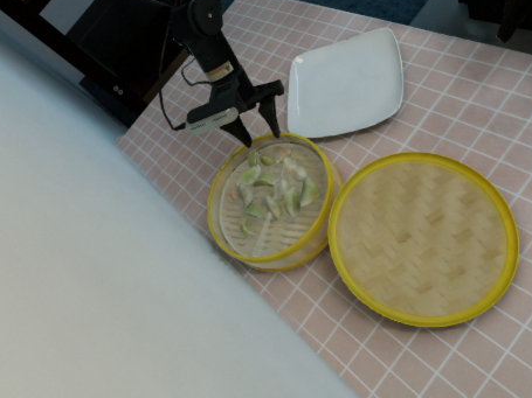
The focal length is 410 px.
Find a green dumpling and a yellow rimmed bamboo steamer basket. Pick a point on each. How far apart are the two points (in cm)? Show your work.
Green dumpling: at (294, 197), depth ≈ 73.7 cm
Yellow rimmed bamboo steamer basket: at (285, 258), depth ≈ 69.4 cm
Gap across the image ≈ 10.1 cm
Depth gap = 73.7 - 69.4 = 4.3 cm
Total distance = sqrt(gap across the image^2 + depth gap^2) = sqrt(10.1^2 + 4.3^2) = 11.0 cm
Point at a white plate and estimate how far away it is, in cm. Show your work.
Position in the image: (349, 100)
Edge pixels: (287, 105), (402, 68)
Apparent size = sqrt((402 - 287)^2 + (105 - 68)^2) = 121 px
Physical size ≈ 23.8 cm
Distance from the camera = focal length * physical size / apparent size = 410 * 23.8 / 121 = 80.6 cm
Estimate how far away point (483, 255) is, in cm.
57.9
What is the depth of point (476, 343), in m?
0.55
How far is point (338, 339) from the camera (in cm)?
63.8
